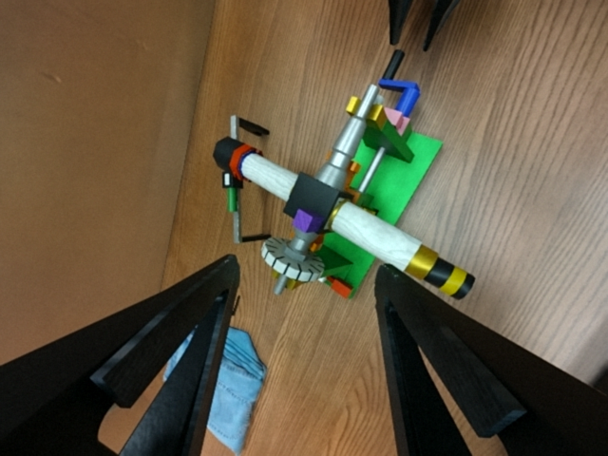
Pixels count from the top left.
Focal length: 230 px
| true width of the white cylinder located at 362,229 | 28 mm |
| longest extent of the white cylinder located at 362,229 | 83 mm |
